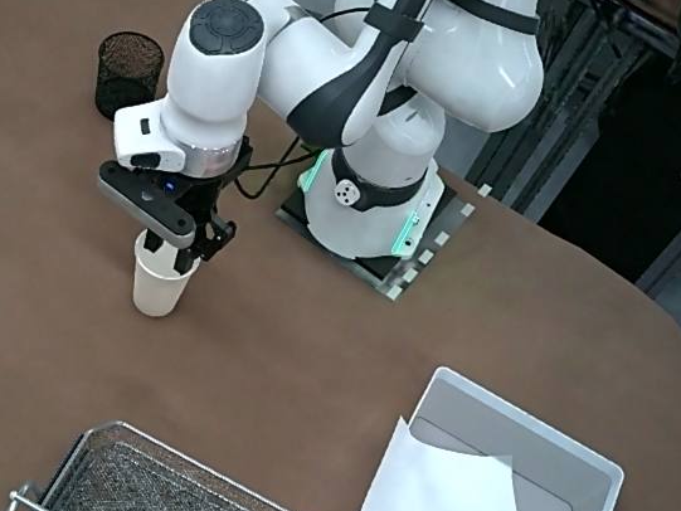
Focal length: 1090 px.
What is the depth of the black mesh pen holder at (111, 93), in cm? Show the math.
True size ≈ 8.2 cm
Opposite edges: (98, 74), (158, 79)
Size in the image = √((158 − 98)² + (79 − 74)²) = 60 px
Distance = focal length × true size ÷ size in the image = 1090 × 8.2 ÷ 60 = 149.0 cm
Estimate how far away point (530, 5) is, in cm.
115.3
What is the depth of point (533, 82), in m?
1.161
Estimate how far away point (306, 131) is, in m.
1.059
